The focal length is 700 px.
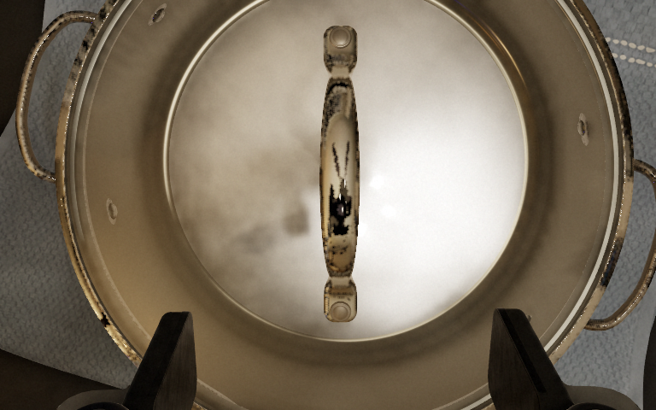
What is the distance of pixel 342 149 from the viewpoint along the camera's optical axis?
0.244 m

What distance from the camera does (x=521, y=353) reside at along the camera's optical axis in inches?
5.41

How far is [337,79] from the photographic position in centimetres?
25.7

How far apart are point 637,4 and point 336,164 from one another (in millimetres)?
260

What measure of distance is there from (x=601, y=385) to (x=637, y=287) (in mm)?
111

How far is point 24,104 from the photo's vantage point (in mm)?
331

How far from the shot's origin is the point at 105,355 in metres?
0.433

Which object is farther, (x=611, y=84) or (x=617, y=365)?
(x=617, y=365)

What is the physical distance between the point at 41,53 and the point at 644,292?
30.6 centimetres

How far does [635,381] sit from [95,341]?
327 mm

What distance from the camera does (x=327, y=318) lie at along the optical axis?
287mm

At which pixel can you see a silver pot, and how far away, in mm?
(24,118), 332 mm

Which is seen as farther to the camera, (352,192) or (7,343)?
(7,343)

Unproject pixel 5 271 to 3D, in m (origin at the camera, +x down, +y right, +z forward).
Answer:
(0.040, -0.197, 0.425)

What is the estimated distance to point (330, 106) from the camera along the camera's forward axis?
0.247m

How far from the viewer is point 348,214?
0.246 meters

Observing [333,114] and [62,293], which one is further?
[62,293]

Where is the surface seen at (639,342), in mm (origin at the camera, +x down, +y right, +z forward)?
(81, 185, 413)
